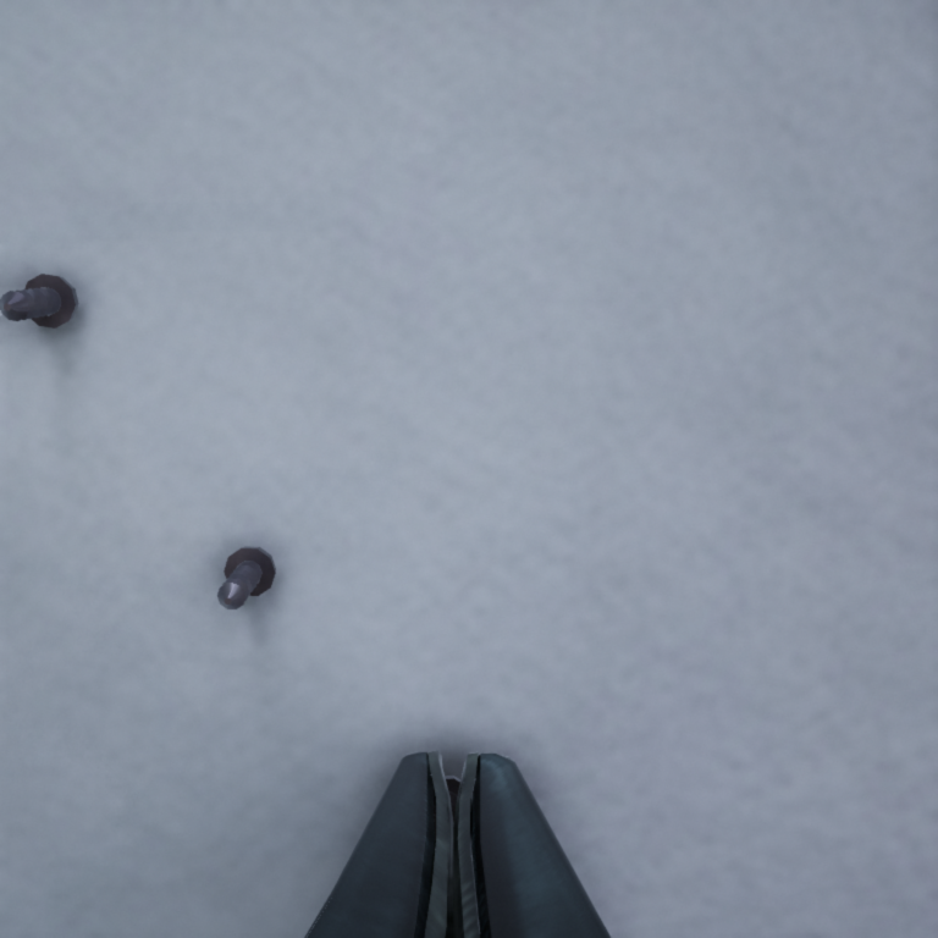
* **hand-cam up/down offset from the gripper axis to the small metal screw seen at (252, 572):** 2 cm up
